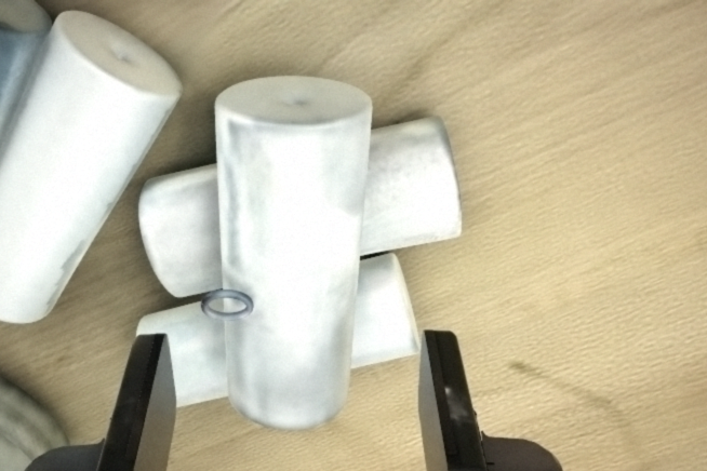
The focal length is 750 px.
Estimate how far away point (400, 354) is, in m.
0.22
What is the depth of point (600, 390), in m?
0.26
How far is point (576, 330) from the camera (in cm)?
24.6
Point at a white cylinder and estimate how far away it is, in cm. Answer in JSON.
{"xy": [266, 203], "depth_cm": 15.4}
